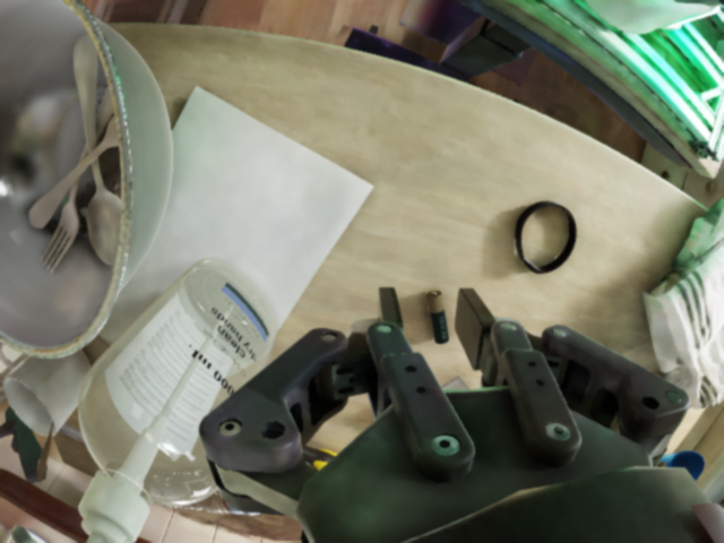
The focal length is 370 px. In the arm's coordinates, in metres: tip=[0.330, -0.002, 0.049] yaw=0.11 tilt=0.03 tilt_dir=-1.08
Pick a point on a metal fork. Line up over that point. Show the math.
Metal fork: at (71, 225)
Going straight down, the gripper lands at: (396, 227)
Error right in the picture ≈ -0.289 m
Error up in the picture ≈ 0.017 m
Picture right, in the arm's axes = (cos(yaw), sin(yaw)) = (cos(0.11), sin(0.11)) = (0.994, 0.110)
Picture up, in the arm's axes = (-sin(yaw), cos(yaw)) = (-0.110, 0.994)
Move = error right × picture right + error up × picture up = -0.289 × (0.994, 0.110) + 0.017 × (-0.110, 0.994) = (-0.289, -0.015) m
New position = tip + move = (0.330, -0.002) + (-0.289, -0.015) = (0.041, -0.017) m
Length of the move = √((-0.289)² + (-0.015)²) = 0.289 m
Already lined up (within 0.02 m)? 0.289 ≥ 0.02, so no
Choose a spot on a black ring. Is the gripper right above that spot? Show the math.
Black ring: at (570, 240)
Going straight down, the gripper lands at: (396, 227)
Error right in the picture ≈ 0.161 m
Error up in the picture ≈ -0.005 m
Picture right, in the arm's axes = (cos(yaw), sin(yaw)) = (cos(0.11), sin(0.11)) = (0.994, 0.110)
Picture up, in the arm's axes = (-sin(yaw), cos(yaw)) = (-0.110, 0.994)
Move = error right × picture right + error up × picture up = 0.161 × (0.994, 0.110) + (-0.005) × (-0.110, 0.994) = (0.161, 0.013) m
New position = tip + move = (0.330, -0.002) + (0.161, 0.013) = (0.491, 0.011) m
Length of the move = √(0.161² + 0.013²) = 0.162 m
Lined up (within 0.02 m)? 0.162 ≥ 0.02, so no
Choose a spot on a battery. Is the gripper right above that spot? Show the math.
Battery: at (439, 321)
Going straight down, the gripper lands at: (396, 227)
Error right in the picture ≈ 0.041 m
Error up in the picture ≈ -0.079 m
Picture right, in the arm's axes = (cos(yaw), sin(yaw)) = (cos(0.11), sin(0.11)) = (0.994, 0.110)
Picture up, in the arm's axes = (-sin(yaw), cos(yaw)) = (-0.110, 0.994)
Move = error right × picture right + error up × picture up = 0.041 × (0.994, 0.110) + (-0.079) × (-0.110, 0.994) = (0.049, -0.074) m
New position = tip + move = (0.330, -0.002) + (0.049, -0.074) = (0.379, -0.076) m
Length of the move = √(0.049² + (-0.074)²) = 0.089 m
Lined up (within 0.02 m)? 0.089 ≥ 0.02, so no
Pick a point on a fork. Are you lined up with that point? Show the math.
Fork: at (42, 212)
Going straight down, the gripper lands at: (396, 227)
Error right in the picture ≈ -0.321 m
Error up in the picture ≈ 0.033 m
Picture right, in the arm's axes = (cos(yaw), sin(yaw)) = (cos(0.11), sin(0.11)) = (0.994, 0.110)
Picture up, in the arm's axes = (-sin(yaw), cos(yaw)) = (-0.110, 0.994)
Move = error right × picture right + error up × picture up = -0.321 × (0.994, 0.110) + 0.033 × (-0.110, 0.994) = (-0.323, -0.003) m
New position = tip + move = (0.330, -0.002) + (-0.323, -0.003) = (0.007, -0.005) m
Length of the move = √((-0.323)² + (-0.003)²) = 0.323 m
Lined up (within 0.02 m)? 0.323 ≥ 0.02, so no
